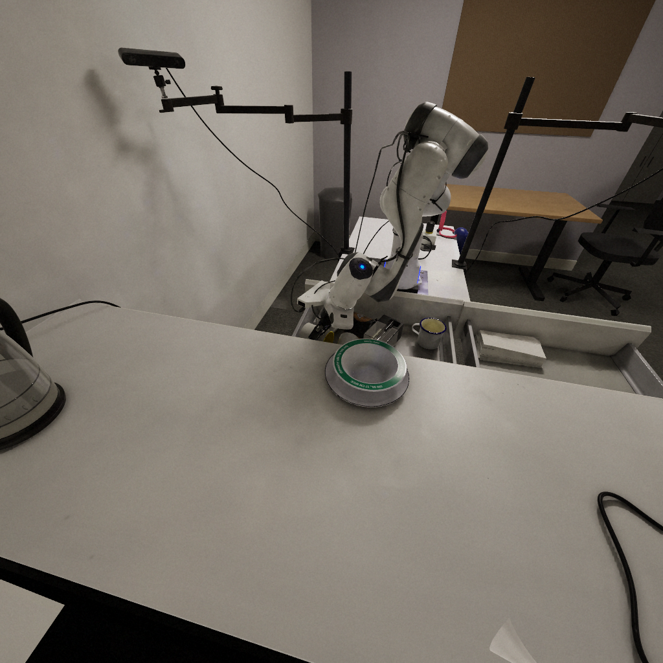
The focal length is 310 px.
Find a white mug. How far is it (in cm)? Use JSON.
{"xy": [432, 340], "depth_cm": 107.1}
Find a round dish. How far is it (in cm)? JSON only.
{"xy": [371, 364], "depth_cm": 74.9}
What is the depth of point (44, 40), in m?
0.759
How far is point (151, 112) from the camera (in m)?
1.099
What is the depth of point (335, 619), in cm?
39.8
